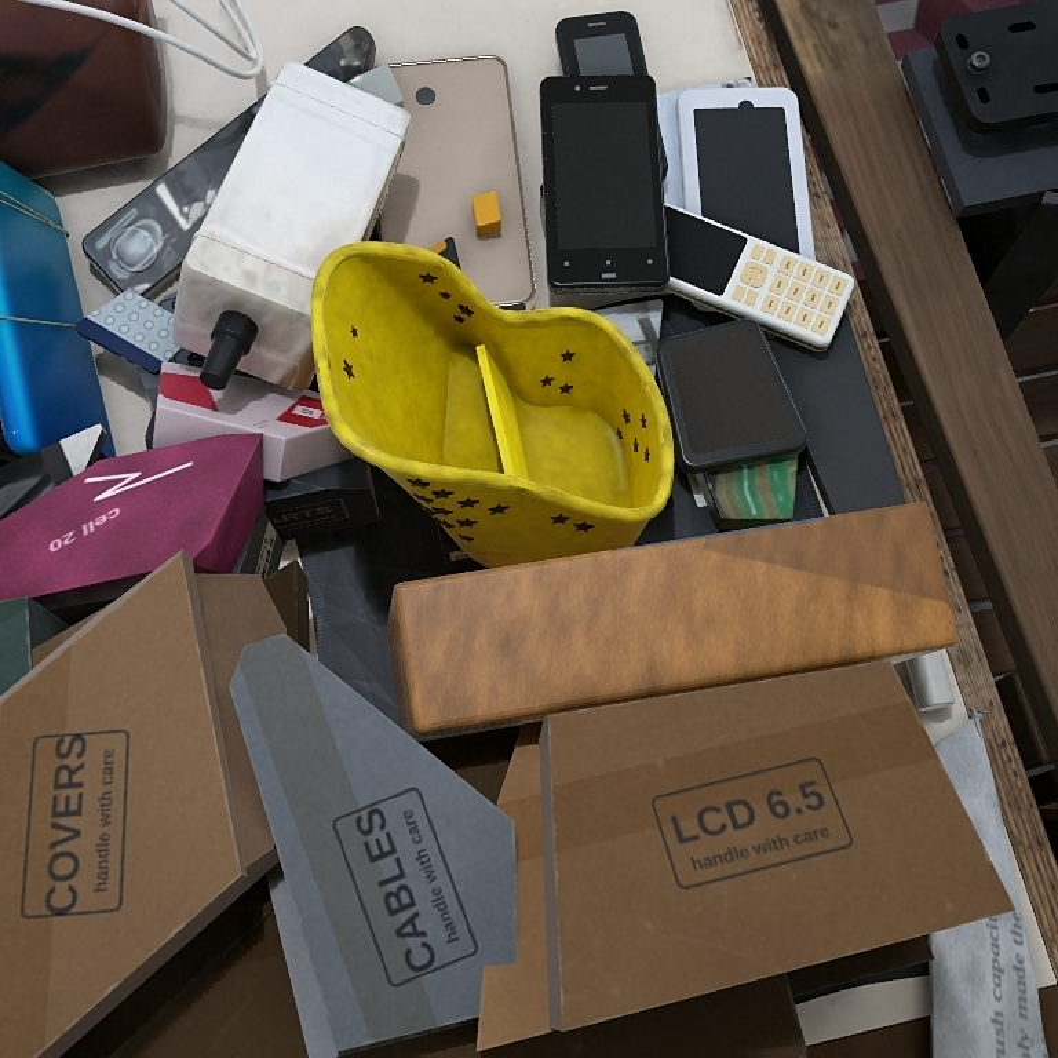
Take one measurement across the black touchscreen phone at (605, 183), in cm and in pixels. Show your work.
Actual size ≈ 6.1 cm
Opposite edges: (542, 186), (662, 182)
Size in pixels = √((662 - 542)² + (186 - 182)²) = 120 px
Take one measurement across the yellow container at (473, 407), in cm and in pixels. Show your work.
Actual size ≈ 16.8 cm
Opposite edges: (314, 355), (670, 488)
Size in pixels = √((670 - 314)² + (488 - 355)²) = 380 px
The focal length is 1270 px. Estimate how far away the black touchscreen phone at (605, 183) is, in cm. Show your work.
Depth = focal length × actual size / size in pixels = 1270 × 6.1 / 120 = 64.6 cm
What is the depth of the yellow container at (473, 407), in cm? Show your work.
Depth = focal length × actual size / size in pixels = 1270 × 16.8 / 380 = 56.1 cm
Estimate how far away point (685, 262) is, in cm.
65.0
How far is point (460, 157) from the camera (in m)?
0.69
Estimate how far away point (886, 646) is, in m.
0.49
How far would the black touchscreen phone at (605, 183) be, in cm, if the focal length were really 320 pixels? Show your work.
Depth = focal length × actual size / size in pixels = 320 × 6.1 / 120 = 16.3 cm
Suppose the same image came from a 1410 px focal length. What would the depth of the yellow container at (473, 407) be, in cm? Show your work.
Depth = focal length × actual size / size in pixels = 1410 × 16.8 / 380 = 62.3 cm
